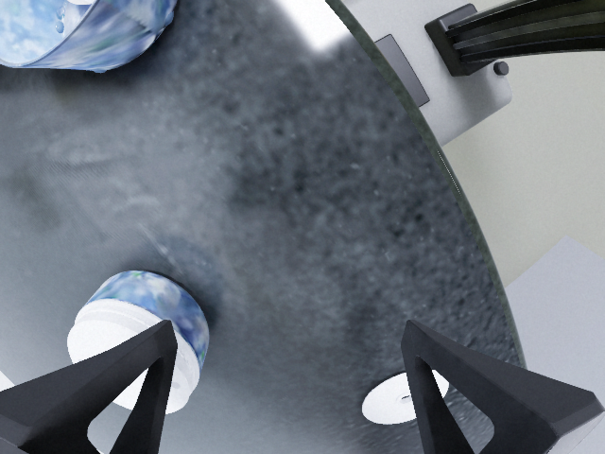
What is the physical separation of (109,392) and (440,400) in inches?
4.02

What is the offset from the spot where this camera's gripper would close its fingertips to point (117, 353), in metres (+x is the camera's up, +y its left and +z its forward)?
(0.006, 0.047, -0.040)

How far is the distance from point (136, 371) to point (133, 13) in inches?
5.45

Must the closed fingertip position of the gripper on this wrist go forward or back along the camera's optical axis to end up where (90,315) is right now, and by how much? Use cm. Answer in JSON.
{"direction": "forward", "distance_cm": 2.7}

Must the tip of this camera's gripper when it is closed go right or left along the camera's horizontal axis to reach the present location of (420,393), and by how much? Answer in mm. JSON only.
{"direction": "right", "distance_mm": 46}

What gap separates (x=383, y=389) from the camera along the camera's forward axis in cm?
23.5

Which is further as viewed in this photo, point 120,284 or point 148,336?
point 120,284

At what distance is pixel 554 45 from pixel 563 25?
0.157 feet

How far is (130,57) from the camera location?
0.13 metres

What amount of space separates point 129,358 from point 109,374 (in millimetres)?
11

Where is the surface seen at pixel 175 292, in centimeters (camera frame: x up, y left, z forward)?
(-4.0, 7.7, 17.5)

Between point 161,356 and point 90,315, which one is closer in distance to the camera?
point 161,356

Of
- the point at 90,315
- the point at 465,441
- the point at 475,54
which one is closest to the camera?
the point at 465,441

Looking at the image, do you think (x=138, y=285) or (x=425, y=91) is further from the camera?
(x=425, y=91)

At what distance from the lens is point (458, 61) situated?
0.60 m

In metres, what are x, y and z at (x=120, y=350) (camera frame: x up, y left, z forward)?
(-0.035, 0.052, 0.073)

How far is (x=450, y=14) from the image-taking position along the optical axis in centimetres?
54.6

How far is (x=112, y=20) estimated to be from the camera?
89 millimetres

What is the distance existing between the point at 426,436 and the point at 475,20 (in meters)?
0.66

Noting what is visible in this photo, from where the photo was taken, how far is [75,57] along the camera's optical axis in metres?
0.09

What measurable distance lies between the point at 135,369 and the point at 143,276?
0.357 feet

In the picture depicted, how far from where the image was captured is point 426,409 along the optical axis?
87 mm

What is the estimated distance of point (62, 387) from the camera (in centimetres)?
4.8

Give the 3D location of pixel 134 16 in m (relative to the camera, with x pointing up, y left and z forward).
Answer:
(0.092, 0.074, 0.100)

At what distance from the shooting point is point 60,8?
0.12 m

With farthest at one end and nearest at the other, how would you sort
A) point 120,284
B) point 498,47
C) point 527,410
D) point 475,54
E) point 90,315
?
point 475,54 > point 498,47 > point 120,284 > point 90,315 > point 527,410

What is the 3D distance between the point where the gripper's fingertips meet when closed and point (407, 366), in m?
0.05
